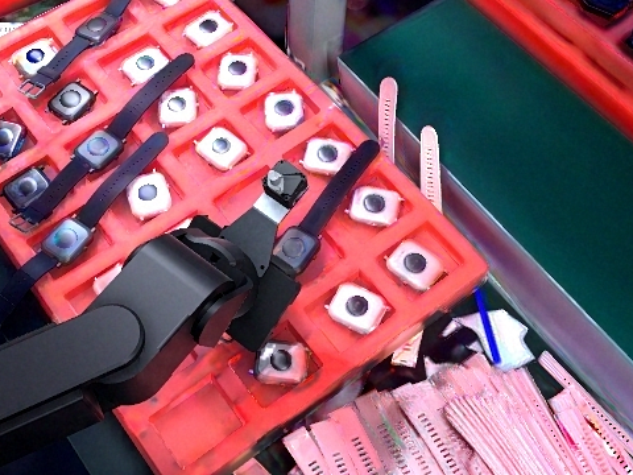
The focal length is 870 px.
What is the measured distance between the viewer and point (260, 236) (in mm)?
662

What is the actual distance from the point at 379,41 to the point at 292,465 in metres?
0.427

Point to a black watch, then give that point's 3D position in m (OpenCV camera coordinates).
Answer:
(289,250), at (-0.024, 0.011, 0.783)

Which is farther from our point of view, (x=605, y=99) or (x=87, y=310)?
(x=605, y=99)

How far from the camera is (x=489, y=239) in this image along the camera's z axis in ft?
2.668

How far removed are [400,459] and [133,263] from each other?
29.4 centimetres

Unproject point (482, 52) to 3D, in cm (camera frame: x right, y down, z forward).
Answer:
(16.7, -18.8, 89.1)

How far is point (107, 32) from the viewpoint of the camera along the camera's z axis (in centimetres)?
90.4

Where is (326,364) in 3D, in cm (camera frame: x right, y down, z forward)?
(0.8, 10.8, 74.4)

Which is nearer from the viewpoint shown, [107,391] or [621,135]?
[107,391]

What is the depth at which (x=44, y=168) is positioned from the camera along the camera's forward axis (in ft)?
2.775

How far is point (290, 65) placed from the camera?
2.949 ft

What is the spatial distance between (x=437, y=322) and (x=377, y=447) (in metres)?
0.151

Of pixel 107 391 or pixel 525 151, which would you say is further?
pixel 525 151

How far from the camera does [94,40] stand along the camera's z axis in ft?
2.943

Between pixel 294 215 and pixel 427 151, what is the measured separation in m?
0.139

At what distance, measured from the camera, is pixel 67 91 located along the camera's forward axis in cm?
87.9

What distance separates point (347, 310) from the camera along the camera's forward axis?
2.526ft
